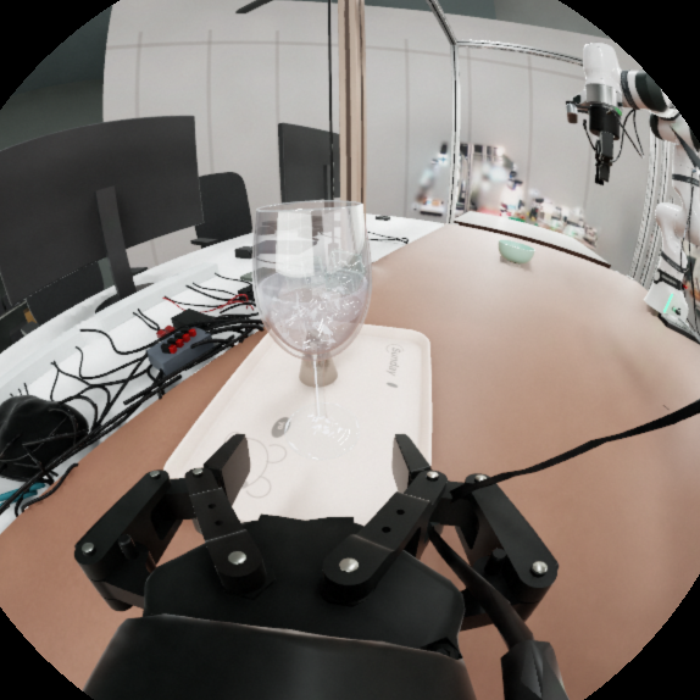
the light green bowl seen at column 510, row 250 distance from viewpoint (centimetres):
80.7
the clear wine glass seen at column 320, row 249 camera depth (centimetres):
14.0
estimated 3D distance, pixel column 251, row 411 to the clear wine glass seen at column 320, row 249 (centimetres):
20.2
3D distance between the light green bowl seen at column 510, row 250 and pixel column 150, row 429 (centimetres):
101.0
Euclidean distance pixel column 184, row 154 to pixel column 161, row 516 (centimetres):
88.2
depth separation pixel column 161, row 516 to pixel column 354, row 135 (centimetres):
35.1
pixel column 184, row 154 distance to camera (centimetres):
58.7
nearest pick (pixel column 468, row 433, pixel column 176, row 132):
pixel column 468, row 433
